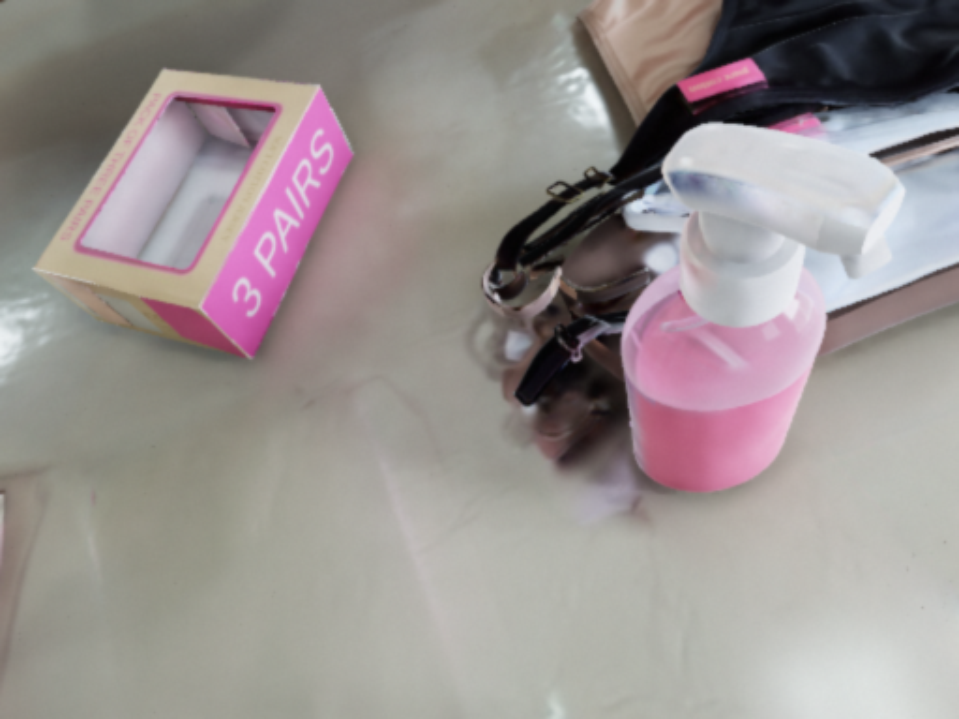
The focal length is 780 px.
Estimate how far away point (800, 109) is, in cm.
29.0
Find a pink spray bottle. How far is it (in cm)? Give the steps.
Location: (686, 377)
Opposite edges: (625, 377), (807, 380)
Size in the image = √((807 − 625)² + (380 − 377)²) = 182 px
Real size ≈ 4.9 cm
Depth = focal length × real size ÷ size in the image = 780 × 4.9 ÷ 182 = 21.0 cm
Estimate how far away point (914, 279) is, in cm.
26.6
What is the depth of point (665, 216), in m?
0.266
